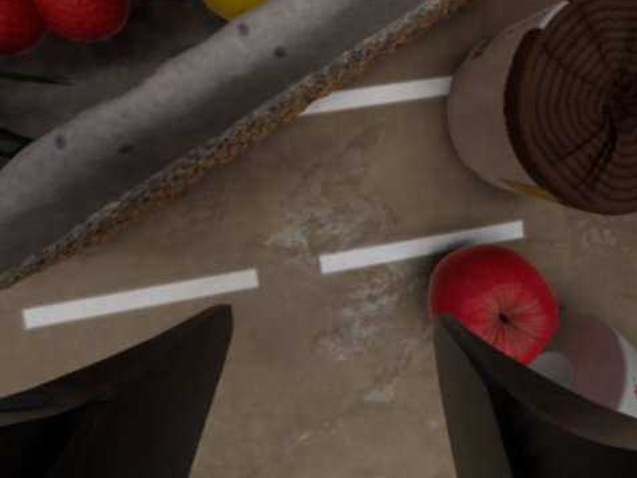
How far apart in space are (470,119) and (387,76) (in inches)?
2.93

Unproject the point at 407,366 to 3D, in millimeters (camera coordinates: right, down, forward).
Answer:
(72, 86, 334)

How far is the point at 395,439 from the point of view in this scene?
34.9cm

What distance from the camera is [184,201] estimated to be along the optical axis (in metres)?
0.301

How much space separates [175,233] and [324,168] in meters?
0.112

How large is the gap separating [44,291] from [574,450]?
0.337 metres

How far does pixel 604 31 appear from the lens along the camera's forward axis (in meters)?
0.166

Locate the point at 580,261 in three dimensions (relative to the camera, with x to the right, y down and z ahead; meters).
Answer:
(0.207, 0.012, 0.313)

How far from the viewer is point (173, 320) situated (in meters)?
0.324

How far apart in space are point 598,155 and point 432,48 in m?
0.142

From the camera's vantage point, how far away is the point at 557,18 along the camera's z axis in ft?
0.540

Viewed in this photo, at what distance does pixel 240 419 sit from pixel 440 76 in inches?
11.31

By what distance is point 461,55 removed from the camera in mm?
271

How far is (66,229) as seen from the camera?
154 millimetres

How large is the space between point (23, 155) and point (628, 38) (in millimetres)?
241

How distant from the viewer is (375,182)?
0.297 m

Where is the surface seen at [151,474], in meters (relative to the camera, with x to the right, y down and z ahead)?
(-0.033, 0.046, 0.105)

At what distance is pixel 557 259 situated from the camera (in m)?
0.312
